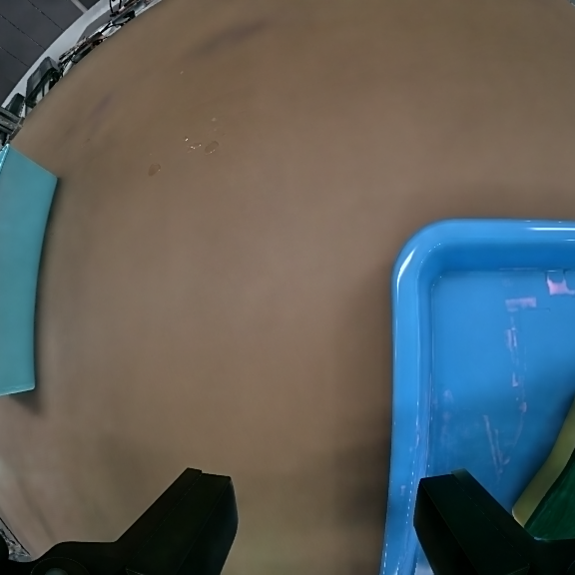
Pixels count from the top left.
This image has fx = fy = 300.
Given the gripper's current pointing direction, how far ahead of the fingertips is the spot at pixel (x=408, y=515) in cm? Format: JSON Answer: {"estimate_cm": 5.9}
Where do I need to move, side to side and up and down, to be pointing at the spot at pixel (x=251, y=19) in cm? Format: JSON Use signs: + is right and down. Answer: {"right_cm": -8.9, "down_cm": -41.5}
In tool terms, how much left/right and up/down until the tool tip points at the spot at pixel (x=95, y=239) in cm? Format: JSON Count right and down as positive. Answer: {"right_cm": -24.2, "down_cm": -13.7}
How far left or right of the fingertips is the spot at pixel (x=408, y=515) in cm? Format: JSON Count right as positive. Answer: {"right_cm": 4.8}
